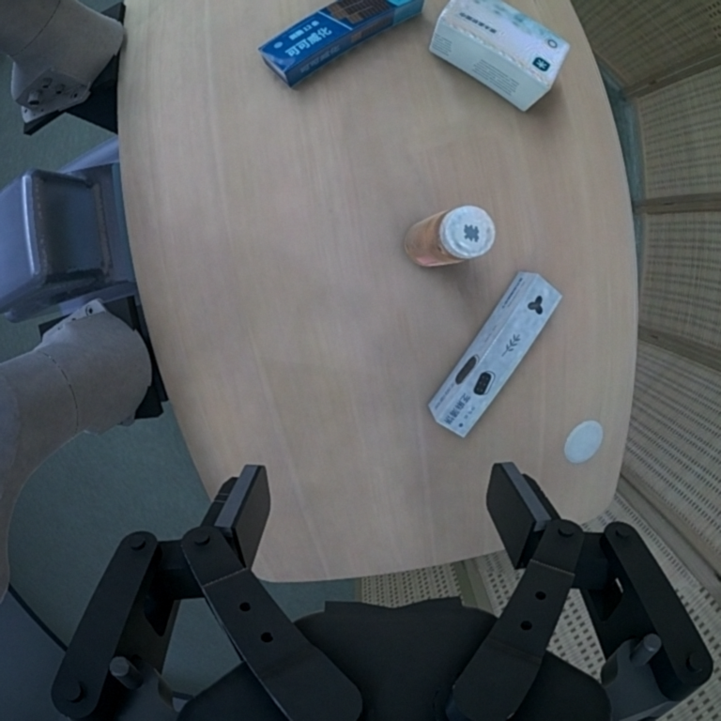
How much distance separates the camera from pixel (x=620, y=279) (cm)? It's roughly 40.5 centimetres from the lens.
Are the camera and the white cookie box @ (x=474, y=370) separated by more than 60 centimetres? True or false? False
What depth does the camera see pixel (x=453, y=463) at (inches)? The depth is 18.8 inches.
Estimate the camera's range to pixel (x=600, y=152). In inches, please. The camera is 14.0 inches from pixel (x=600, y=152).
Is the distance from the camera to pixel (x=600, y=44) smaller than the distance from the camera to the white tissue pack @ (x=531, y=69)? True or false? False
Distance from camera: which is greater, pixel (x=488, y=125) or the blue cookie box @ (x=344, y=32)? pixel (x=488, y=125)
